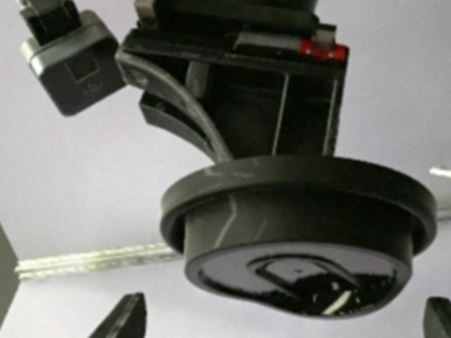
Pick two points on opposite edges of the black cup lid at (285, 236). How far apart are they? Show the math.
True size ≈ 8.8 cm
Edges: (161, 236), (435, 236)
Size in the image = 435 - 161 = 274 px
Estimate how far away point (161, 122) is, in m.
0.26
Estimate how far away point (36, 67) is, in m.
0.25
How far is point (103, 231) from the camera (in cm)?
95.5
